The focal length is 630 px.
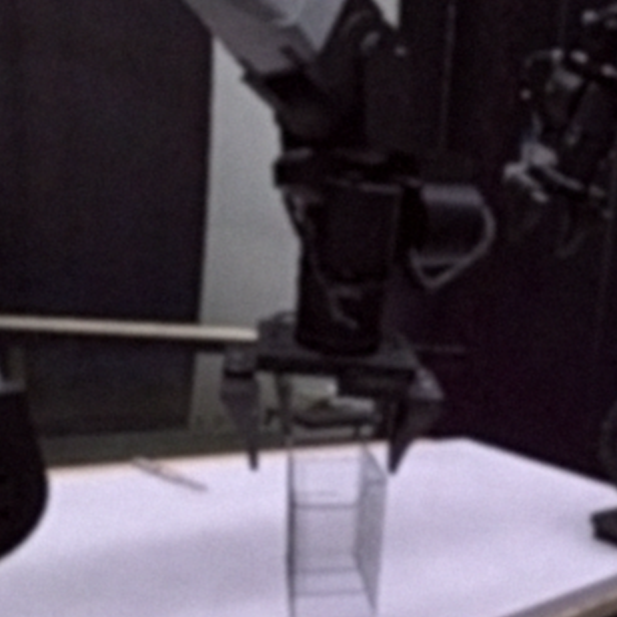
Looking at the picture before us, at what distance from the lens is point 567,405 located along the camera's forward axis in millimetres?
1748

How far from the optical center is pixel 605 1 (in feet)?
5.851

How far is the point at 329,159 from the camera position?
39.1 cm

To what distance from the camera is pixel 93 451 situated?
6.844 ft

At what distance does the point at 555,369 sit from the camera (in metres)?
1.806

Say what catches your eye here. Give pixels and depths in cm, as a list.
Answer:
- clear plastic pen holder (319,561): 40.8 cm

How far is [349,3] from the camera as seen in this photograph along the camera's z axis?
37.2 cm

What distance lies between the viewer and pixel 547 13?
1964mm
